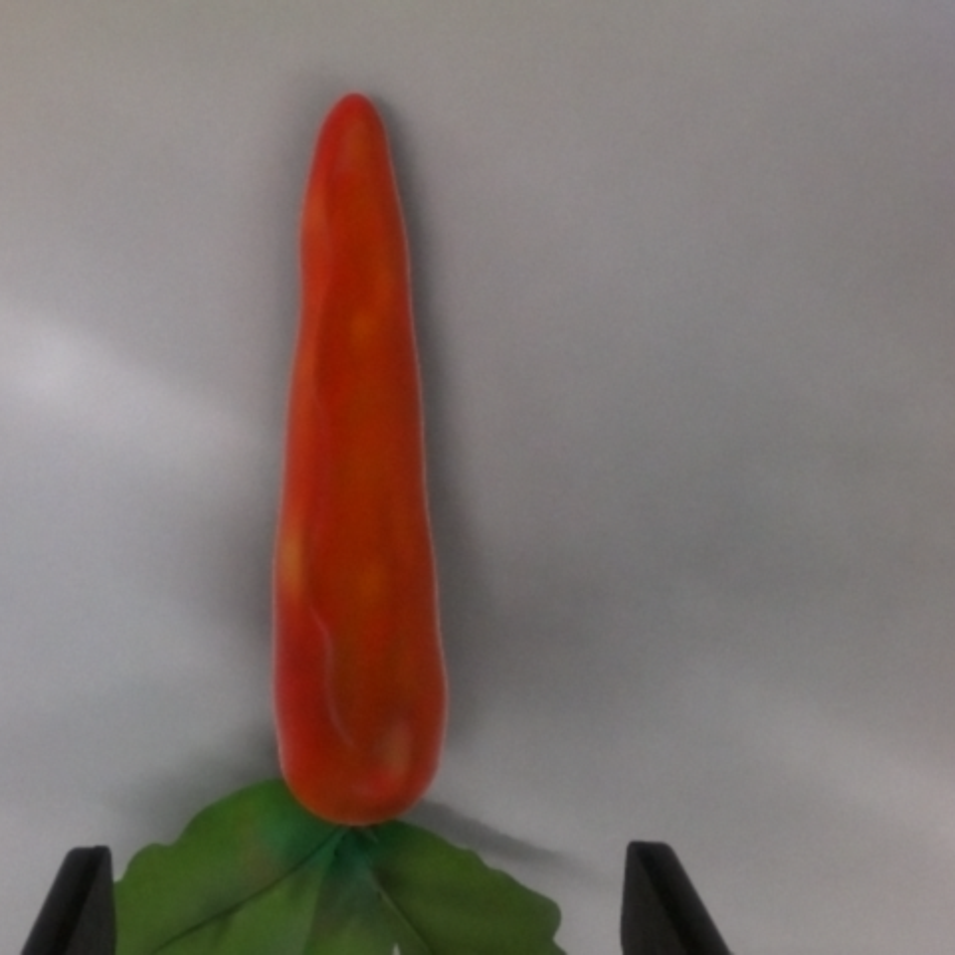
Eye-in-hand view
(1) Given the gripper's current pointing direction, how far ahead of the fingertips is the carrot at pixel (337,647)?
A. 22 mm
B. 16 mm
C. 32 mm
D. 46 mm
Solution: D. 46 mm
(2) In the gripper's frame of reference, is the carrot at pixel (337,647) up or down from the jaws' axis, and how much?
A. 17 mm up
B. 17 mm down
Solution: A. 17 mm up
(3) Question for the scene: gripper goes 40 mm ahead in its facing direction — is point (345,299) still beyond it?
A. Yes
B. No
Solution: A. Yes
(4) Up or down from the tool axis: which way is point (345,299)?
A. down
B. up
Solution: B. up
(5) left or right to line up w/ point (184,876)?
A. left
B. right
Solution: A. left
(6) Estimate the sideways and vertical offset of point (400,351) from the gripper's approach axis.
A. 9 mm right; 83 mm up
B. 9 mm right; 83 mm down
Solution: A. 9 mm right; 83 mm up
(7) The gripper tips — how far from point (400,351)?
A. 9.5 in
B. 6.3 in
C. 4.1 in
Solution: C. 4.1 in
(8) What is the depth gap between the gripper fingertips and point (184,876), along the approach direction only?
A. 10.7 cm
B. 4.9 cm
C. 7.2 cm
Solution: B. 4.9 cm
